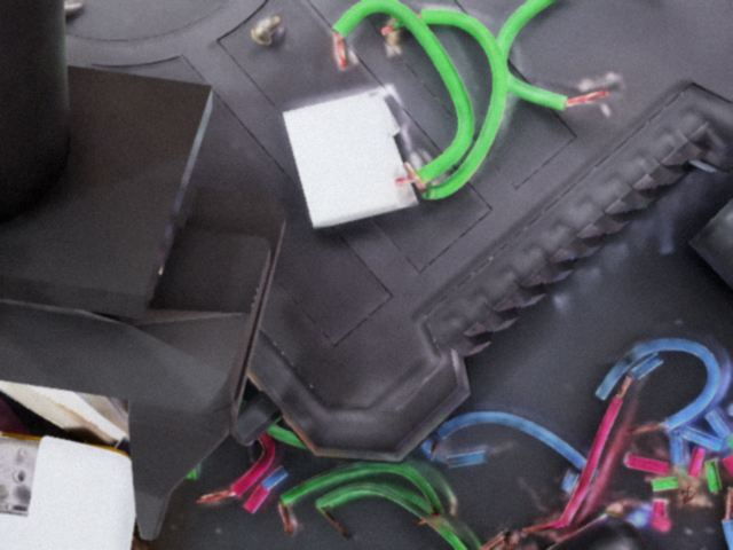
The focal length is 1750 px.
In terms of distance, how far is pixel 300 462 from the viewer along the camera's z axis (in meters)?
0.489

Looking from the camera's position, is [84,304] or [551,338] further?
[551,338]

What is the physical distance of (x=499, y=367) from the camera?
19.30 inches

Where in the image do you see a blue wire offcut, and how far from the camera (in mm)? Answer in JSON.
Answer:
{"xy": [630, 355], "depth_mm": 486}

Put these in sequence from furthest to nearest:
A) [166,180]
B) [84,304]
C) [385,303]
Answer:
[385,303] > [166,180] > [84,304]

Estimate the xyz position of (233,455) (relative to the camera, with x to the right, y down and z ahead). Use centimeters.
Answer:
(-3.7, 5.0, 48.9)

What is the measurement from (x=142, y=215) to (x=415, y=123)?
123mm

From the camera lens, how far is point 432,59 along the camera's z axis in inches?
17.07

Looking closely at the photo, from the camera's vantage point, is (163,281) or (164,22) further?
(164,22)

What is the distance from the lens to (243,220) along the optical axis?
0.375 meters

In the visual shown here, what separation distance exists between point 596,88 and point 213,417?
0.502 ft

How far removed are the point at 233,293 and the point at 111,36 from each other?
0.118 m

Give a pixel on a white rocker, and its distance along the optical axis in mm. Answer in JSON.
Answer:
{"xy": [336, 151], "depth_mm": 430}

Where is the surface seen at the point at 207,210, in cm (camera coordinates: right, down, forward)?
(-3.4, -1.4, 37.7)

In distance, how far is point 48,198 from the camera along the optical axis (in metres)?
0.330

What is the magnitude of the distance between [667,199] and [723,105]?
0.062 m

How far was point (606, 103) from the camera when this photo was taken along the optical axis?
0.435 meters

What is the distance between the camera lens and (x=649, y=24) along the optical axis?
1.432ft

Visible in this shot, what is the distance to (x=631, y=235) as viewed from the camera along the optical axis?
49.3 centimetres

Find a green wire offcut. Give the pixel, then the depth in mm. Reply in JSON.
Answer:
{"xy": [300, 489], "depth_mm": 485}
